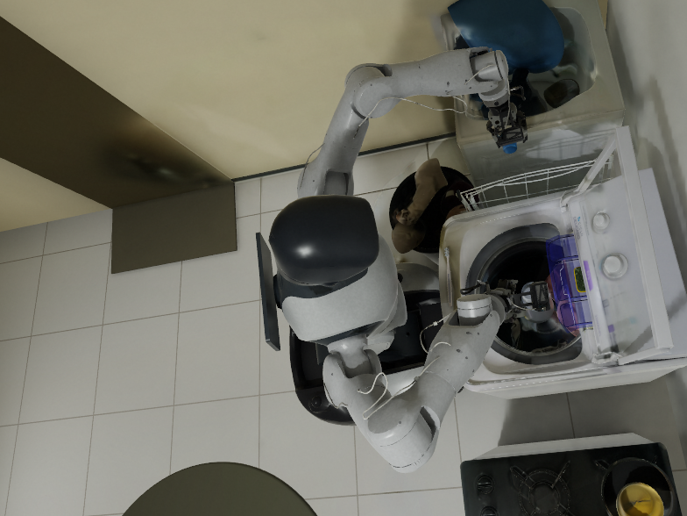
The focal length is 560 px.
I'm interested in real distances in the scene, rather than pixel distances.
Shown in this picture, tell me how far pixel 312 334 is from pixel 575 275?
0.774m

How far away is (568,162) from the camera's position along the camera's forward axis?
77.08 inches

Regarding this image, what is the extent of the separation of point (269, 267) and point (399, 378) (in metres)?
0.908

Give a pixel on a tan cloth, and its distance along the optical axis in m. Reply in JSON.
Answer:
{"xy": [430, 168], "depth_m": 2.248}

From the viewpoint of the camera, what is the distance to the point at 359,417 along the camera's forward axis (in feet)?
3.750

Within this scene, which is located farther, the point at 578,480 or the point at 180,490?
the point at 180,490

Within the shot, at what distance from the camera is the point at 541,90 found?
219.0cm

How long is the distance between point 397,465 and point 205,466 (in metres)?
1.395

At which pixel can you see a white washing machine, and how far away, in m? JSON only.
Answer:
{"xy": [646, 283], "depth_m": 1.096}

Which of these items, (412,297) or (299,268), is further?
(412,297)

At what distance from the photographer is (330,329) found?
129.6 centimetres

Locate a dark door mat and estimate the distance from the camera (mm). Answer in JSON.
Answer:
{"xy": [218, 226], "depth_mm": 3148}

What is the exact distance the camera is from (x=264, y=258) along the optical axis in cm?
144.1

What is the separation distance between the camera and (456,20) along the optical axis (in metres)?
1.860

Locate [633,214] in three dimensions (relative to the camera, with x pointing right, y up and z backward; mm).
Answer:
(624, 93, -1141)

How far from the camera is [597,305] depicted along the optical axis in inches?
57.26

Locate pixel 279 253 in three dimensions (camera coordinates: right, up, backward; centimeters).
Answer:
(-11.5, 1.1, -106.6)

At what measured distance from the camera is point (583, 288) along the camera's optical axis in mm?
1523

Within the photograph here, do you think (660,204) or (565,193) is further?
(565,193)

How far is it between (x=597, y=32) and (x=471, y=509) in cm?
151.0
